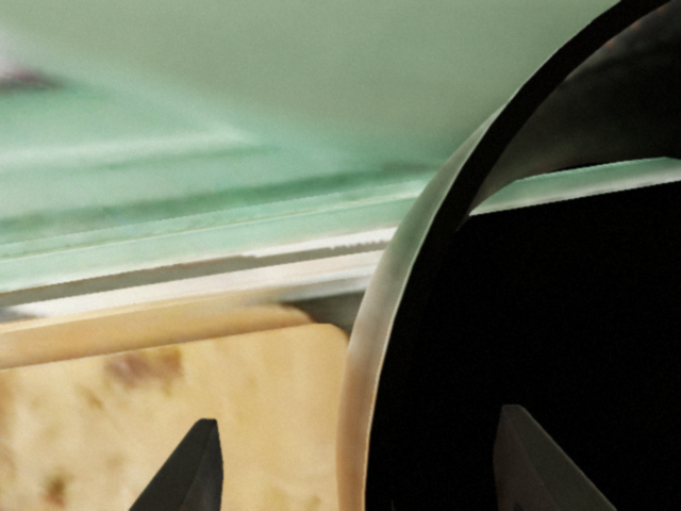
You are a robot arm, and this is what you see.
the surface at column 29, row 160 to the surface at column 641, row 487 straight line:
7.9 inches.
the surface at column 183, row 454 to the surface at column 147, row 170 straight line:
4.5 inches.
the surface at column 464, row 307 to the surface at column 361, row 224 straight line:
1.6 inches.
camera range to the surface at column 183, row 454:
4.2 inches.
deeper of the surface at column 361, row 224 and the surface at column 302, row 3:
The surface at column 302, row 3.
distance from camera to the surface at column 29, row 160:
7.8 inches.
the surface at column 464, row 307 camera distance:
8.1 inches.
